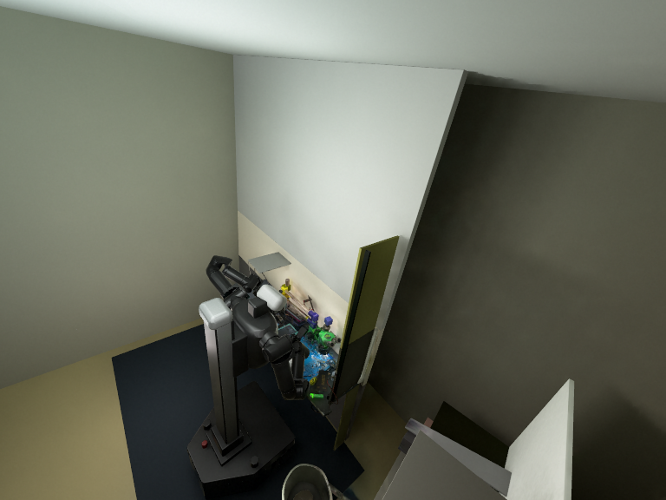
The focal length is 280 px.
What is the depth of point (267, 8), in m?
0.594
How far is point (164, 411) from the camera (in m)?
2.271
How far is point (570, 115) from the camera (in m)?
1.201
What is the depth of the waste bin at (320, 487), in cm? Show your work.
Real span ≈ 28.8 cm
Edge pixels: (284, 481), (327, 481)
Apparent span = 327 - 284 = 43 px
Depth = focal length · real span / apparent span = 280 · 28.8 / 43 = 187.5 cm
